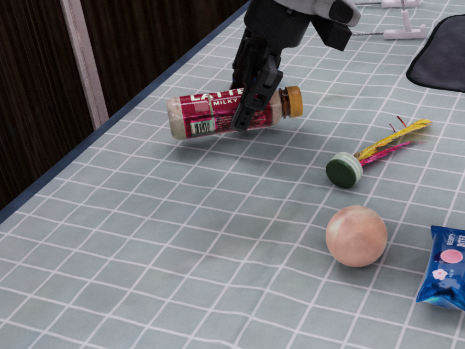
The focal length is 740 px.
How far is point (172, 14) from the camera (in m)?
1.658
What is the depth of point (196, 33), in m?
1.707
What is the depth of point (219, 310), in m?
0.716
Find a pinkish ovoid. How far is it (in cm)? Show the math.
Location: (345, 235)
Opposite edges: (325, 236), (387, 236)
Size in the image = 387 - 325 = 62 px
Physical size ~ 6.1 cm
Distance = focal length * physical size / size in the image = 740 * 6.1 / 62 = 72.8 cm
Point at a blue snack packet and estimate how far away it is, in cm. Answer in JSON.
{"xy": [457, 268], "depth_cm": 68.8}
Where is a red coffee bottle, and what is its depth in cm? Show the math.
Location: (216, 113)
Opposite edges: (204, 93), (210, 135)
Size in the image = sqrt((210 - 204)**2 + (135 - 93)**2) = 42 px
Physical size ~ 5.4 cm
Distance = focal length * physical size / size in the image = 740 * 5.4 / 42 = 95.1 cm
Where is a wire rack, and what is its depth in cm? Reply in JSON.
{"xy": [398, 34], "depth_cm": 120.6}
